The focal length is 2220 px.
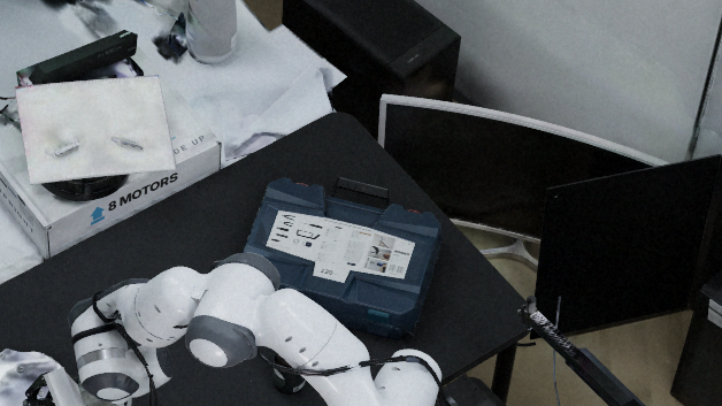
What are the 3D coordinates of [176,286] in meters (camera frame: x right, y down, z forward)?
(-0.311, 0.142, 3.756)

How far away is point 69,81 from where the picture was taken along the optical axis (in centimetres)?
464.0

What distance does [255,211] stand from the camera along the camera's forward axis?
465.7cm

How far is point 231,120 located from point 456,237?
0.58 metres

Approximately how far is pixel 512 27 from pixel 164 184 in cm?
122.1

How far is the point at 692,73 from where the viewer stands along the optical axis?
5084 mm

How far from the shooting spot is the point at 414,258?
14.725ft

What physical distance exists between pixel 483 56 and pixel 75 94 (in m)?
1.43

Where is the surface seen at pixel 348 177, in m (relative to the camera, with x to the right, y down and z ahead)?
(-0.026, -0.054, 4.725)

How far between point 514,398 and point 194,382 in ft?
3.73

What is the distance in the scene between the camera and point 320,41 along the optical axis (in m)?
5.45

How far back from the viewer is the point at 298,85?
4905 millimetres

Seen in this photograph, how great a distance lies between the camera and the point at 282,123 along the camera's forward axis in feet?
15.81

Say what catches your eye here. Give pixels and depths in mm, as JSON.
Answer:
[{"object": "dark blue tool box", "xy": [316, 238], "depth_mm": 4509}, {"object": "black disc", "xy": [90, 188], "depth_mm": 4512}, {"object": "white flat panel", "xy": [53, 123], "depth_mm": 4526}]

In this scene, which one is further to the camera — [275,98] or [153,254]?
[275,98]

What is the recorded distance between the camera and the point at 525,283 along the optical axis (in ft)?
18.02

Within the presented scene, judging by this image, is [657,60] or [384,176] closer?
[384,176]

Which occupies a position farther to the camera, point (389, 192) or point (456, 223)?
point (456, 223)
